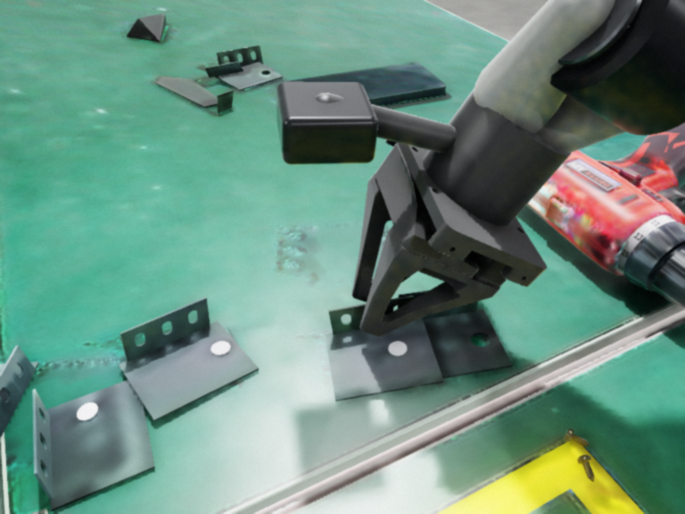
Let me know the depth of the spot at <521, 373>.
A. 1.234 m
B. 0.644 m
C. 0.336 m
C.
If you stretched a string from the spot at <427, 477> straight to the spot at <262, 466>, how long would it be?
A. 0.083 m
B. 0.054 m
A.
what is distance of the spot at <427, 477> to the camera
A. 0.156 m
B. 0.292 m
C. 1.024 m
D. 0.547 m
B.
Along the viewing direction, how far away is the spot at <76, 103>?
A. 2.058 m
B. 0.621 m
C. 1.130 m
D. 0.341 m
B.
